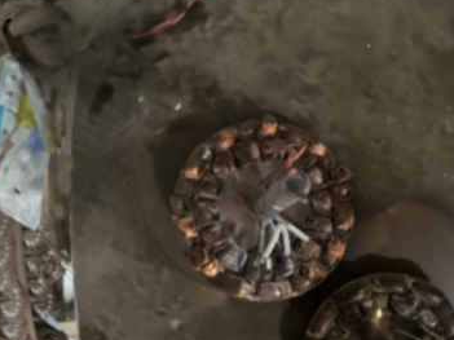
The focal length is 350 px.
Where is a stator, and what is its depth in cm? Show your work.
Pixel: (280, 238)
Endpoints: (198, 146), (327, 275)
Size in pixels = √((327 − 198)² + (275 − 146)²) = 182 px
True size ≈ 13.8 cm
Distance from the camera = focal length × true size / size in pixels = 350 × 13.8 / 182 = 26.5 cm
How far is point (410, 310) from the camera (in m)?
0.255
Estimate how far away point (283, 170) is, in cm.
16.6
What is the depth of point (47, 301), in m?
1.031
